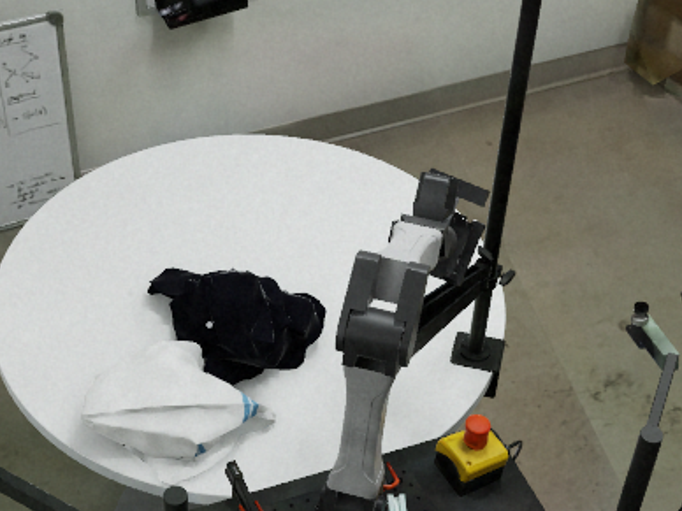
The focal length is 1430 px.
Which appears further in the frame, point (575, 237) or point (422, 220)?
point (575, 237)

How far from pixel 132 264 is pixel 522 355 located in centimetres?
119.8

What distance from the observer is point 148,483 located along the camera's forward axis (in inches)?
87.58

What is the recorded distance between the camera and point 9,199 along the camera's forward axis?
11.918 ft

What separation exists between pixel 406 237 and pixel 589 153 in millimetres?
2275

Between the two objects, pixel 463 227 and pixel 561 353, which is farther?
pixel 561 353

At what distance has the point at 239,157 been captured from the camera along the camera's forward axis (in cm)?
281.1

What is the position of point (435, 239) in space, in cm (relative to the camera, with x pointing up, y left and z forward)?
(2.1, -12.4, 188.5)

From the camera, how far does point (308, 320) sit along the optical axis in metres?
2.384

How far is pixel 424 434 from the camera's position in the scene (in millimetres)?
2318

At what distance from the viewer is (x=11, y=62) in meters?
3.399

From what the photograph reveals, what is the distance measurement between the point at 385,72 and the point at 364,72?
0.219 ft

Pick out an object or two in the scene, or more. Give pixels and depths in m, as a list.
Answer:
- white cloth (137, 408): 2.226 m
- yellow emergency stop box (489, 460): 2.066 m
- black pole (521, 74): 2.036 m
- black cloth (225, 331): 2.356 m

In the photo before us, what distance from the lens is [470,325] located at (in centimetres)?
250.3

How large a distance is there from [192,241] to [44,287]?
0.916ft

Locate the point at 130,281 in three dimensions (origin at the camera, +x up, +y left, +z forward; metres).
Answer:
(-0.047, 0.370, 2.543)

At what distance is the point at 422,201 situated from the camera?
198.7 centimetres

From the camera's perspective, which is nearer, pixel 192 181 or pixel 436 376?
pixel 436 376
